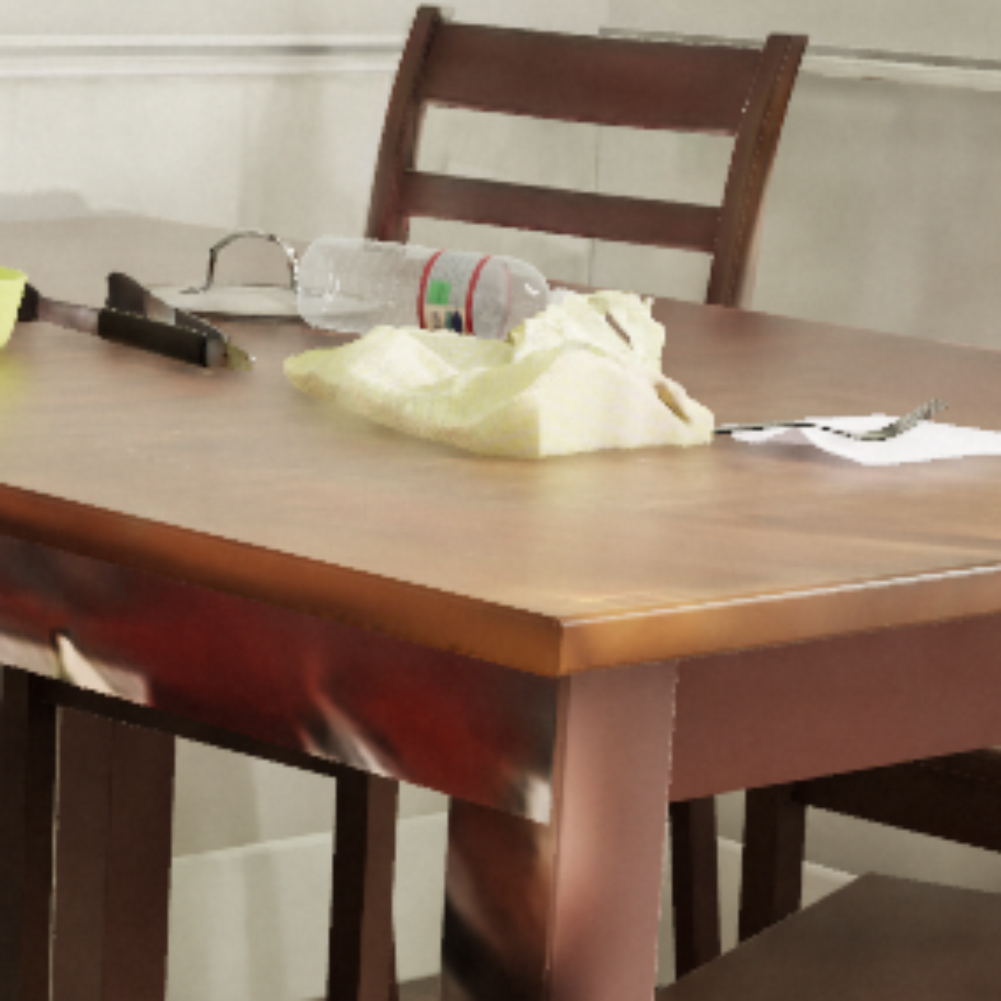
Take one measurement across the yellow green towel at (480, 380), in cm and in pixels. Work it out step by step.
Real span ≈ 22.7 cm
Edge pixels: (308, 394), (660, 367)
Apparent span = sqrt((660 - 308)^2 + (394 - 367)^2) = 353 px
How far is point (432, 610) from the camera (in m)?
1.878
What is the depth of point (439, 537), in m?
2.012
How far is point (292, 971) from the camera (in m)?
3.850
